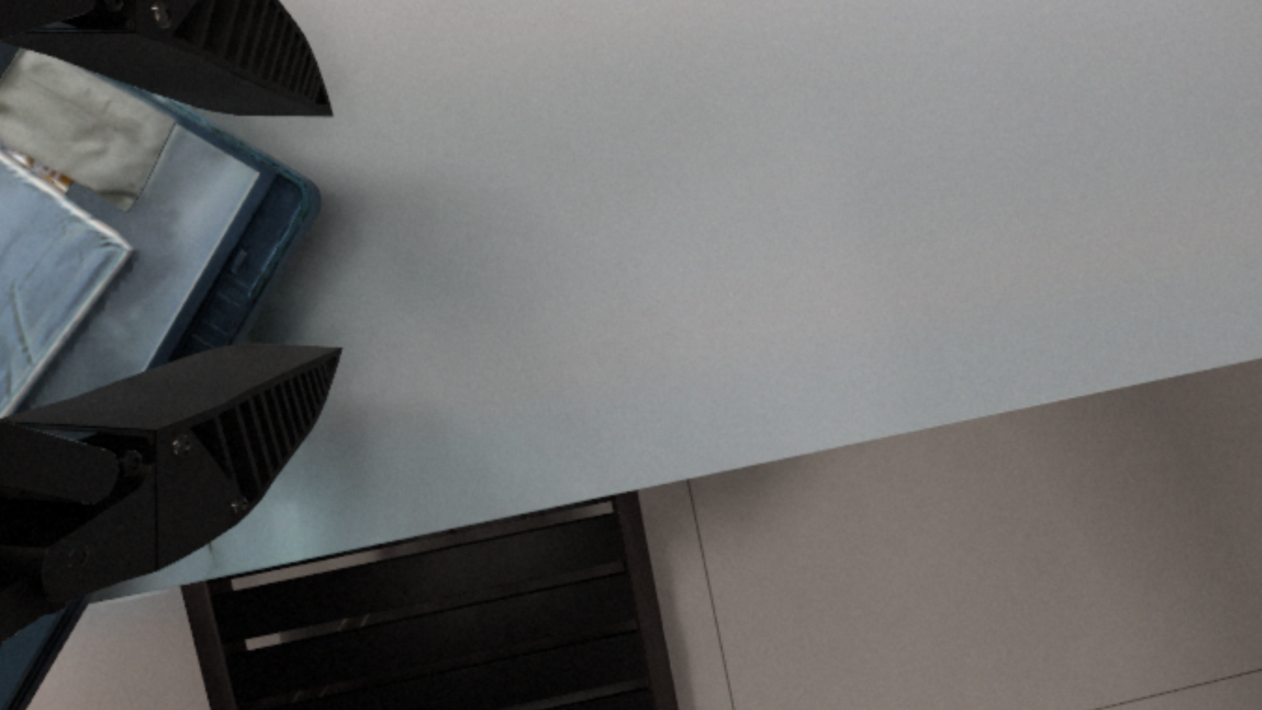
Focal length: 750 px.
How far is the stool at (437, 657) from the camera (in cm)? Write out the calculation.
Physical size ≈ 34.8 cm
Edge pixels: (209, 705), (660, 611)
Size in pixels = sqrt((660 - 209)^2 + (705 - 611)^2) = 461 px
Depth = focal length * physical size / size in pixels = 750 * 34.8 / 461 = 56.6 cm
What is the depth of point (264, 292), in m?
0.184
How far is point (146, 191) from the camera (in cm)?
17.9
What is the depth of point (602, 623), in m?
0.580
